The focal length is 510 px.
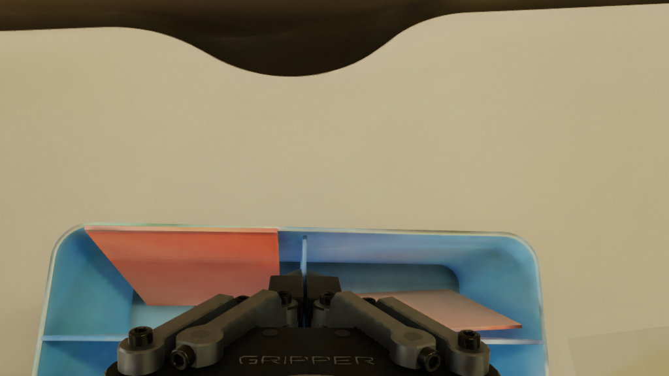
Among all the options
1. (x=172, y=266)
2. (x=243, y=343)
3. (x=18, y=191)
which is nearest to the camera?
(x=243, y=343)

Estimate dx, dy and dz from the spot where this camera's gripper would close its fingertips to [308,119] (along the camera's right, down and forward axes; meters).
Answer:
(-0.004, -0.087, 0.123)

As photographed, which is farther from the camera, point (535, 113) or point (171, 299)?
point (535, 113)

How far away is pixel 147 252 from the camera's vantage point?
221 mm

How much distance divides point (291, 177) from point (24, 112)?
0.185m

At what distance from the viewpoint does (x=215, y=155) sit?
13.63 inches

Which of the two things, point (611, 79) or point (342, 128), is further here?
point (611, 79)

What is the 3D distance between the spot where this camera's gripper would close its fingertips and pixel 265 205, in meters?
0.112

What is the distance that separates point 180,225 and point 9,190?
7.55 inches

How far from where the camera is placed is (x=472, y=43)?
388 millimetres

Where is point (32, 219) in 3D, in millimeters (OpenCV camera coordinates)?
(-193, 20, 324)

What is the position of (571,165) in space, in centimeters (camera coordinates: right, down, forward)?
(17.1, -1.6, 36.7)

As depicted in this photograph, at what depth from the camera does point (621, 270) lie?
34.9 centimetres

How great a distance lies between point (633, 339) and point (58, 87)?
423 mm

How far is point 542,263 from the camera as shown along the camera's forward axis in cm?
34.5

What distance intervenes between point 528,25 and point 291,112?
20.0cm

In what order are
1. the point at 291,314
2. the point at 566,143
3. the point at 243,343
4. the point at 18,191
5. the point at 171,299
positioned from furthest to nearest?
the point at 566,143
the point at 18,191
the point at 171,299
the point at 291,314
the point at 243,343

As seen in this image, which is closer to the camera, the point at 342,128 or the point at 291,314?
the point at 291,314

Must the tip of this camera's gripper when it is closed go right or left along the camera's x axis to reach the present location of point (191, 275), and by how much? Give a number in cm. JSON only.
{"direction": "left", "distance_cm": 5.5}

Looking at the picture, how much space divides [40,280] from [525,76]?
1.188 feet

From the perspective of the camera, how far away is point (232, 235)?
0.207 metres

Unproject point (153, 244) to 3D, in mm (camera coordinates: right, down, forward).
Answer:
(-76, 24, 213)

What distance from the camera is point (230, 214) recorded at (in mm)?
336

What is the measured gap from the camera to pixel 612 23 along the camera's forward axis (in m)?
0.404

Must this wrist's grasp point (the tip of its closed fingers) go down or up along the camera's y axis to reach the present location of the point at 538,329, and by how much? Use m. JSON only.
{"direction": "down", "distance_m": 0.020}

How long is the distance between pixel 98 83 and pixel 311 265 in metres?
0.198

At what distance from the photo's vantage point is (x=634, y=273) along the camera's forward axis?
1.145 ft
